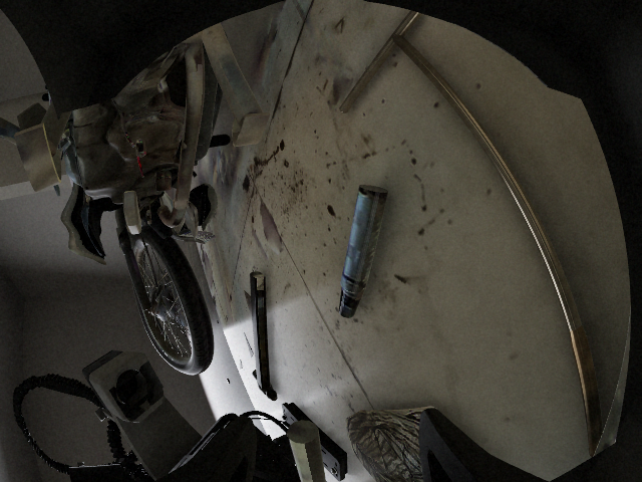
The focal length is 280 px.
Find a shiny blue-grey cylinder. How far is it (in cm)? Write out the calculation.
Pixel: (352, 290)
Edges: (347, 249), (374, 254)
Size in the image = sqrt((374 - 347)**2 + (254 - 249)**2) = 27 px
True size ~ 2.5 cm
Distance from the camera = focal length * true size / size in the image = 280 * 2.5 / 27 = 25.9 cm
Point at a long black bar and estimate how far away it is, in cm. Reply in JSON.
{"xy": [264, 357], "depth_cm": 56.0}
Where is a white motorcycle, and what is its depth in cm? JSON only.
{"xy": [181, 103], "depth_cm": 35.7}
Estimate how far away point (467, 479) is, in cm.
4.3
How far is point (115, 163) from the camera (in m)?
0.357
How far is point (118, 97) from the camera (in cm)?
28.5
